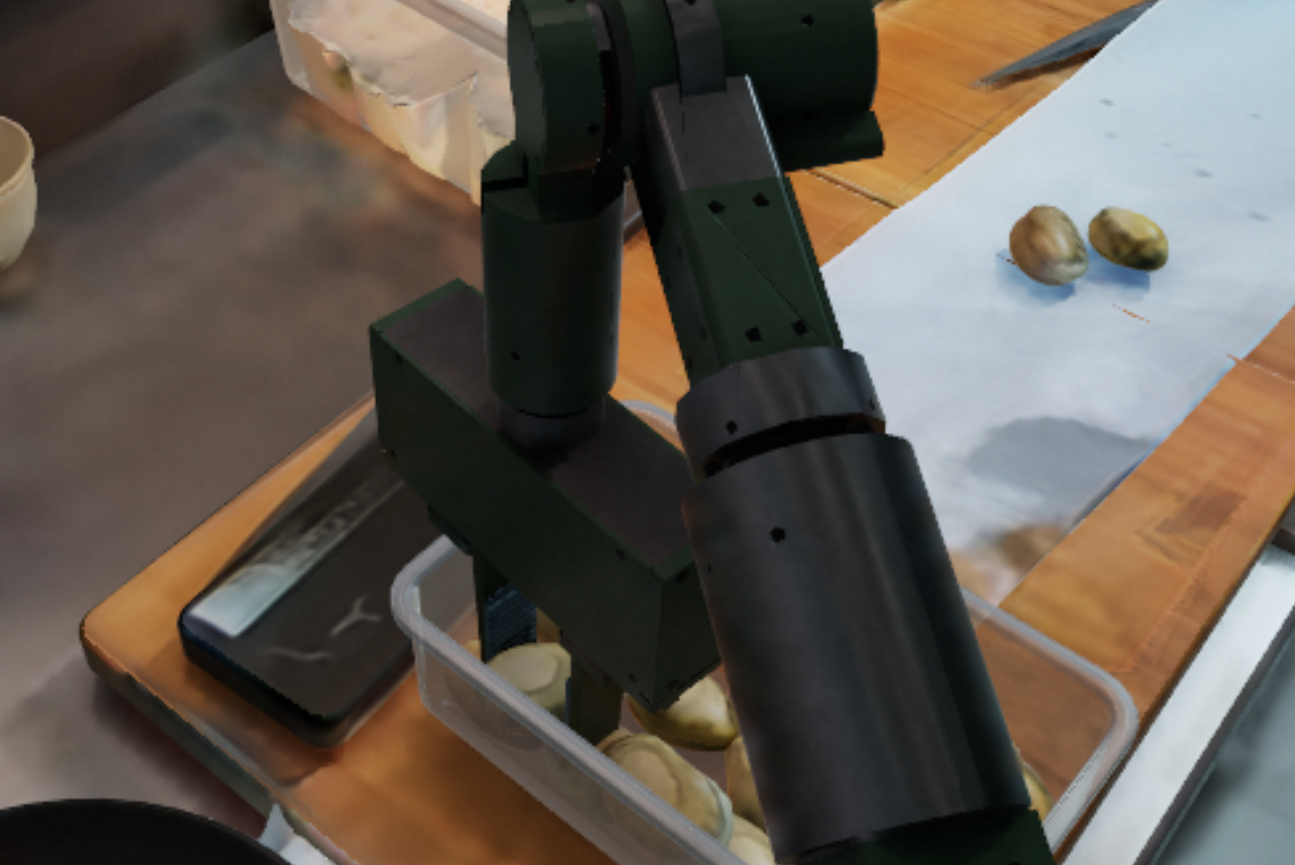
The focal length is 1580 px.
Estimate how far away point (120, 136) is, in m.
1.07
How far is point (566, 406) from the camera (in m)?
0.50
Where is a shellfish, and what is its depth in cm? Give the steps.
Position in the image: (1129, 228)
Edge pixels: (1089, 225), (1167, 252)
Span in the image = √((1167 − 1089)² + (252 − 225)²) = 83 px
Real span ≈ 4.2 cm
Depth = focal length × real span / span in the image = 1580 × 4.2 / 83 = 80.0 cm
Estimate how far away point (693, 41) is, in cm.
42.3
